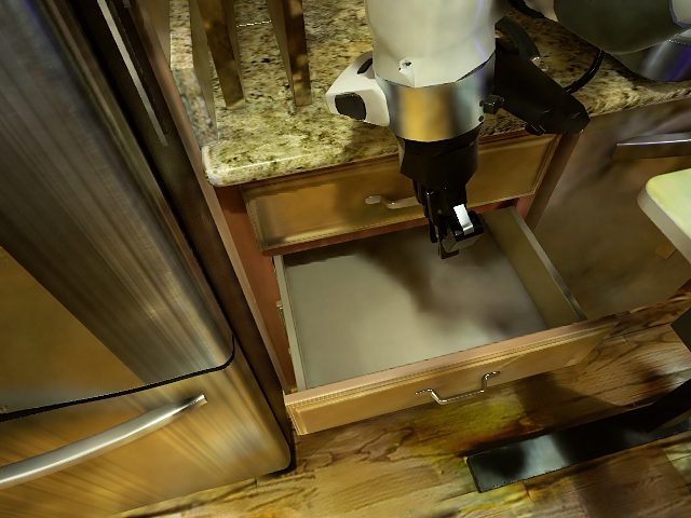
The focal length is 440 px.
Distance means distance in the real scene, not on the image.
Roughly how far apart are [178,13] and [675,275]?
1.28m

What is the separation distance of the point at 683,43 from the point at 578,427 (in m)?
0.92

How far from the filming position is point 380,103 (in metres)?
0.33

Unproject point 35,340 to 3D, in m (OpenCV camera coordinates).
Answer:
(-0.319, 0.084, 0.455)

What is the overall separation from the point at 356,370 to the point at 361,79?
0.48 metres

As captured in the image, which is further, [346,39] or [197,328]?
[346,39]

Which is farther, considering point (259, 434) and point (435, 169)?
point (259, 434)

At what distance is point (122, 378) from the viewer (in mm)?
557

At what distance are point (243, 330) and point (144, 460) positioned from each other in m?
0.33

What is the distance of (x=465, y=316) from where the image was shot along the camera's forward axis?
75.3 cm

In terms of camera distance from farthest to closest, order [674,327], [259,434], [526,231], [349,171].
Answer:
1. [259,434]
2. [526,231]
3. [349,171]
4. [674,327]

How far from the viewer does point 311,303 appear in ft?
2.55

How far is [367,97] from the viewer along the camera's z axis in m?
0.34

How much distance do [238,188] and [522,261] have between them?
1.619 ft

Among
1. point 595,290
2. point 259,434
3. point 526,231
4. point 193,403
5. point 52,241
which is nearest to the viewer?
point 52,241

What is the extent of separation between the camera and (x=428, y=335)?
735 mm

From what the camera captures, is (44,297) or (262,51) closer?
(44,297)

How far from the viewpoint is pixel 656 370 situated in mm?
1267

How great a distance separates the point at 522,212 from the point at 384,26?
60.0 centimetres

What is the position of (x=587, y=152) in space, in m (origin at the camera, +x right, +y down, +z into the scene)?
(0.373, -0.164, 0.682)

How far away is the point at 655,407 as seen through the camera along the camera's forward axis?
1.05 meters

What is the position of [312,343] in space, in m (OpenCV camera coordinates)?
(-0.054, 0.140, 0.732)

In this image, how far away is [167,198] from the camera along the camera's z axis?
43.7 centimetres
